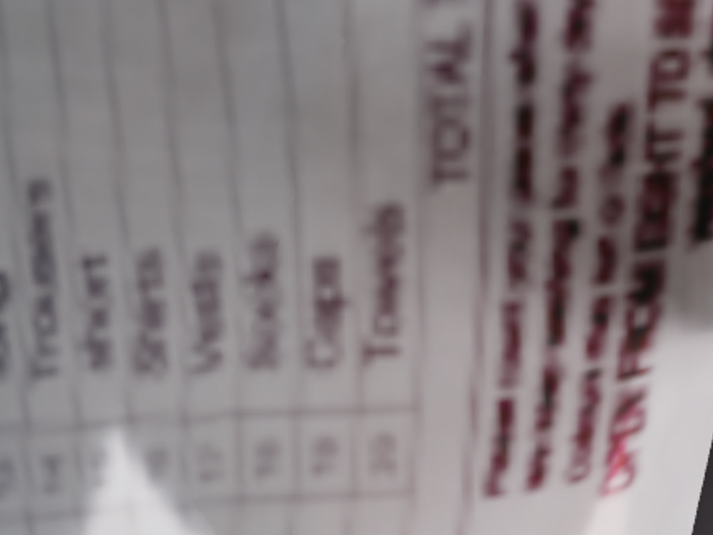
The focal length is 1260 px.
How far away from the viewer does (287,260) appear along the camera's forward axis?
0.249 ft

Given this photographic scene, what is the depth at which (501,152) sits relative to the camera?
7.6 cm

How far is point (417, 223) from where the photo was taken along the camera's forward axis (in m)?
0.076

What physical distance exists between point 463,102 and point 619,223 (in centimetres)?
1.3

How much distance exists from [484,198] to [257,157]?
0.046 feet

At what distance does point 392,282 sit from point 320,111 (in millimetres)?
11

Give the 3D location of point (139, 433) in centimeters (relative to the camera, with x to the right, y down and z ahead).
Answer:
(-1.4, 1.0, 7.8)

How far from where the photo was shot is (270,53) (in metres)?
0.073

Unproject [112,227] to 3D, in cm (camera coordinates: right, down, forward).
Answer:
(-1.5, -0.2, 7.6)

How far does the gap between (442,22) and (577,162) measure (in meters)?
0.012

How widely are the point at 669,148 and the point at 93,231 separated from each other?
36 mm

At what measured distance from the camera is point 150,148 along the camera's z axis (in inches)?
2.96

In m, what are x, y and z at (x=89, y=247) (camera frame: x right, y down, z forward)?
(-0.016, -0.001, 0.077)

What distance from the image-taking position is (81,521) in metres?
0.079

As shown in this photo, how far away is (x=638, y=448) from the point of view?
8.6 centimetres

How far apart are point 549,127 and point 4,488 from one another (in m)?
0.041

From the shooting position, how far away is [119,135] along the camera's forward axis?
75mm

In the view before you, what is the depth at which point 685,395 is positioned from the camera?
8.8cm
